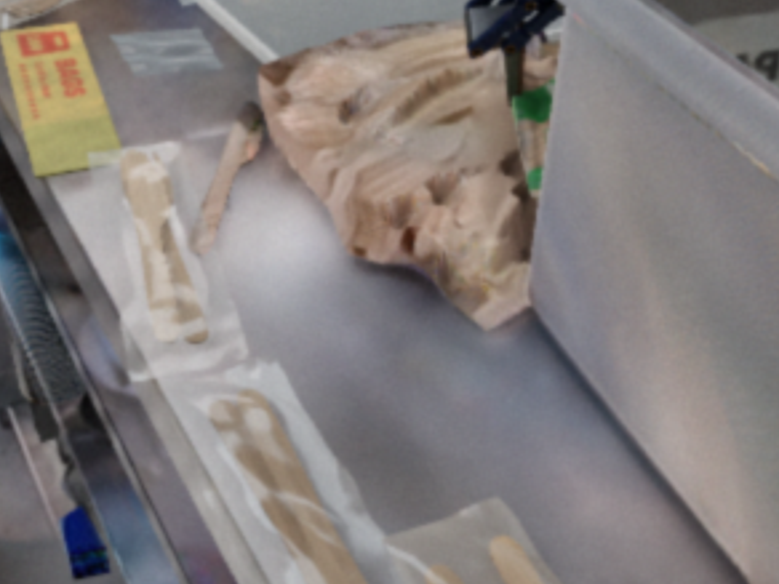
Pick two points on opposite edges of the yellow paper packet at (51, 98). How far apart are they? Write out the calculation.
Actual span ≈ 5.2 cm
Edge pixels: (18, 107), (98, 88)
Span in pixels = √((98 - 18)² + (107 - 88)²) = 82 px
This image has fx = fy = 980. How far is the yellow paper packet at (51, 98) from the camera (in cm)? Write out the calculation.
Distance from the camera = focal length × actual span / span in pixels = 980 × 5.2 / 82 = 62.1 cm
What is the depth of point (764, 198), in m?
0.310
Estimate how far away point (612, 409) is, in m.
0.431
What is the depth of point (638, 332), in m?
0.397
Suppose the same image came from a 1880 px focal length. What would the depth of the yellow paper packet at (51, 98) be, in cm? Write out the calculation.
Distance from the camera = focal length × actual span / span in pixels = 1880 × 5.2 / 82 = 119.2 cm
